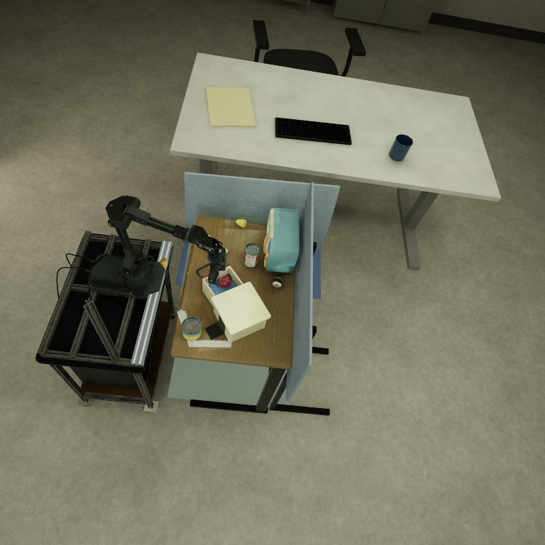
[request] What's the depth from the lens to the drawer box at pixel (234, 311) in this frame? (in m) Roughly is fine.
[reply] 1.4 meters
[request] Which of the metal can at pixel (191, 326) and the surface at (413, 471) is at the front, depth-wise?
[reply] the metal can at pixel (191, 326)
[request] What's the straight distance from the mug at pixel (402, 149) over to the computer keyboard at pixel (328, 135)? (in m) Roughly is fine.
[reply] 0.3 meters
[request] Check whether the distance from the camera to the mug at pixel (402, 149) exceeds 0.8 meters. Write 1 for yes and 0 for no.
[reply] 1
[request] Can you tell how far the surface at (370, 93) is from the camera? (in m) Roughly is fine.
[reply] 2.2 meters
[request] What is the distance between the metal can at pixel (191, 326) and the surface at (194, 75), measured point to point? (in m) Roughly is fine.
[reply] 1.4 meters
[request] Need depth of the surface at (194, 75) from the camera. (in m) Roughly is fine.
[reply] 2.1 meters
